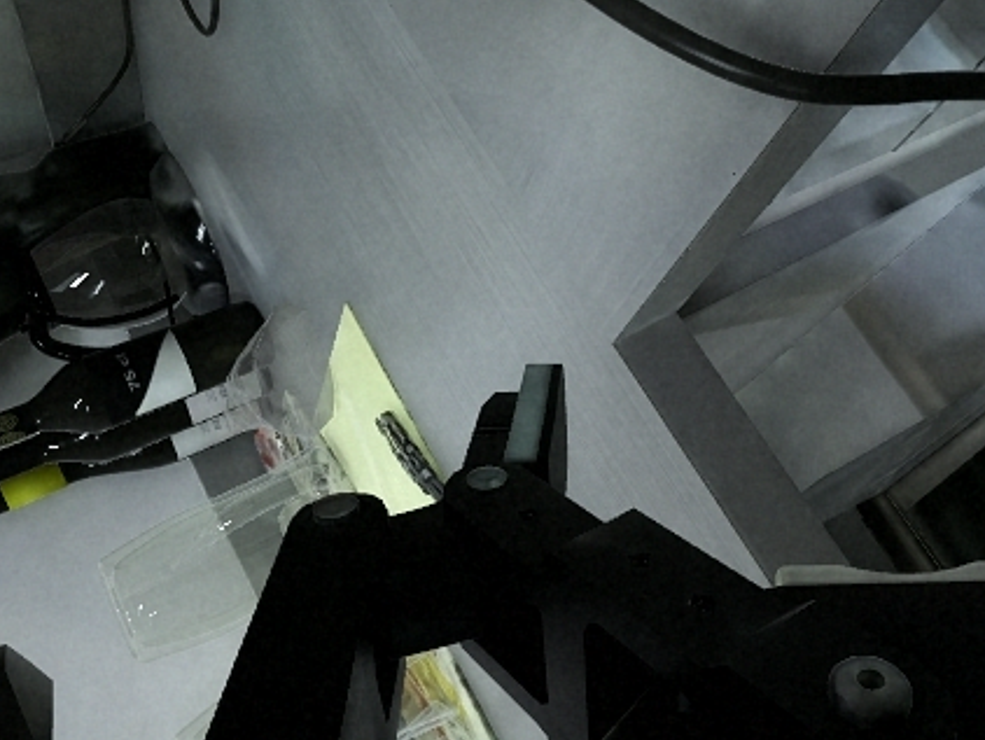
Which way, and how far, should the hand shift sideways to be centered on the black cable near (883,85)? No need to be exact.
right: 4 cm
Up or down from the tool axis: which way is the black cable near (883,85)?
up
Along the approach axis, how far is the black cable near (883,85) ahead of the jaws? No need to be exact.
9 cm
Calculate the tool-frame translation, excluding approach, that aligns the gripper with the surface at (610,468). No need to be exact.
left: 3 cm, down: 15 cm
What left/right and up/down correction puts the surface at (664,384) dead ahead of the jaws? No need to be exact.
left: 1 cm, down: 10 cm
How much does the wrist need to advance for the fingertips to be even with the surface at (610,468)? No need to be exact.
21 cm
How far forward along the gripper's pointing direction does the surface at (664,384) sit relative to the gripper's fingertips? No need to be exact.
19 cm
